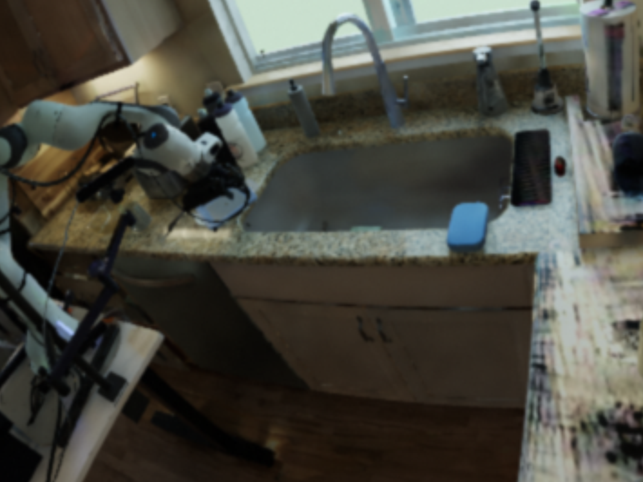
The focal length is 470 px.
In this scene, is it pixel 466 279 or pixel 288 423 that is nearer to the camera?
pixel 466 279

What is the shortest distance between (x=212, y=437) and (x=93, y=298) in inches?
30.85

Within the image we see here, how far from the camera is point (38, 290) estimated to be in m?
1.21

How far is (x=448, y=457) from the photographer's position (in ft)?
4.90

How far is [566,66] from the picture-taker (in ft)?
3.67

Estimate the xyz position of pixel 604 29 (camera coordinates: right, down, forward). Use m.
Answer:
(0.642, -0.481, 0.855)

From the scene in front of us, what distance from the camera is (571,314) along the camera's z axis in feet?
2.38

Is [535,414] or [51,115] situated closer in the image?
[535,414]

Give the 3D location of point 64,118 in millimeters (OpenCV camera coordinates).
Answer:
(-649, -270, 1020)

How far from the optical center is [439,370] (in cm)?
136.2

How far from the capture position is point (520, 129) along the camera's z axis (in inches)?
45.24

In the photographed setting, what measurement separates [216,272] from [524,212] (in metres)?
0.88

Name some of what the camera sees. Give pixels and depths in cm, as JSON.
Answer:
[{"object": "paper towel roll", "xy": [609, 48], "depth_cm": 87.8}, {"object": "dishwasher door", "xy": [216, 327], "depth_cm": 166.2}, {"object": "sink cabinet door", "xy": [497, 357], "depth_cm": 121.2}]

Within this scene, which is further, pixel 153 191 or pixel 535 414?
pixel 153 191

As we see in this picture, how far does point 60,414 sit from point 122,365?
0.766ft

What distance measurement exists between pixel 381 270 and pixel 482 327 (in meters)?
0.31

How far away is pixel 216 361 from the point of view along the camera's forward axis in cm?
194.5

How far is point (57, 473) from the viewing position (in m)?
0.99
